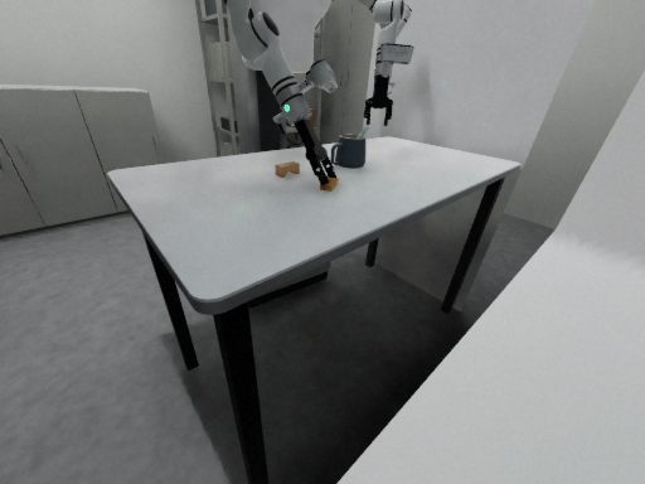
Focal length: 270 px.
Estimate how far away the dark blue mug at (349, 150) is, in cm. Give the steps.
Real size: about 10.6 cm
Edges: (331, 148), (366, 153)
Size in the image = sqrt((366 - 331)^2 + (153 - 148)^2) = 35 px
Distance from the camera = focal length * real size / size in the image = 270 * 10.6 / 35 = 81.8 cm
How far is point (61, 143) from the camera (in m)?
1.673
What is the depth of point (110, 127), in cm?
179.5
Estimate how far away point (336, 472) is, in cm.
77.7
